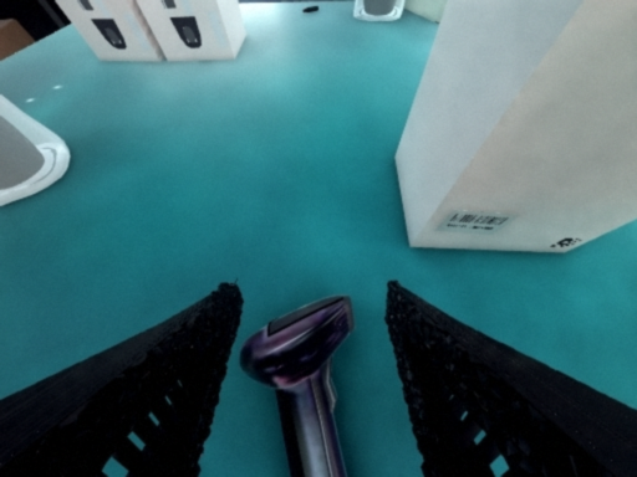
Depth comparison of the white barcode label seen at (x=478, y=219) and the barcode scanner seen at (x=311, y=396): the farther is the white barcode label.
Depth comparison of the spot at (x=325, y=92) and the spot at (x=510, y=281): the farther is the spot at (x=325, y=92).
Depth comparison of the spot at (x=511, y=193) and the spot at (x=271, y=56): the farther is the spot at (x=271, y=56).
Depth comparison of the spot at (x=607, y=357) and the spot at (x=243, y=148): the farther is the spot at (x=243, y=148).
